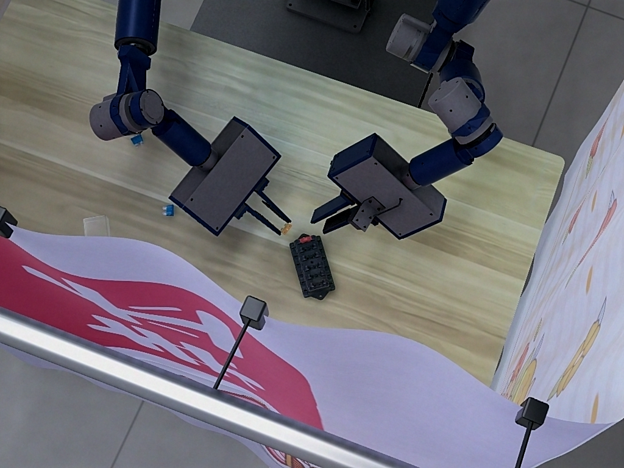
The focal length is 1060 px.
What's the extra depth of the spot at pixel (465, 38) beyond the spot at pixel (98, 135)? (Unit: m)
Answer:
1.19 m
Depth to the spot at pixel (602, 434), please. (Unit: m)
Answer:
2.36 m
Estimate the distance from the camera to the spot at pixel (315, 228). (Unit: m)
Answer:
1.74 m
